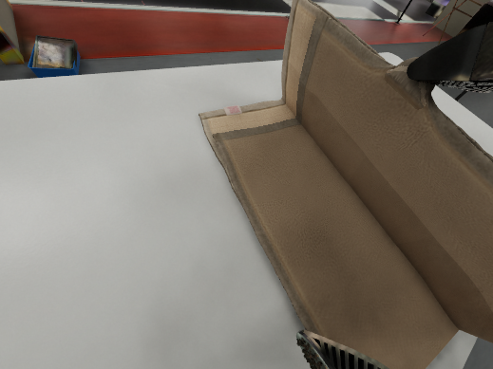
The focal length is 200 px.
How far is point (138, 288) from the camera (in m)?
0.19
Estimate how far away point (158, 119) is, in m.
0.31
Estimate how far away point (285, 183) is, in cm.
29.4
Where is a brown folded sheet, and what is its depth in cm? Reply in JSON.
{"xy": [348, 219], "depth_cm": 28.3}
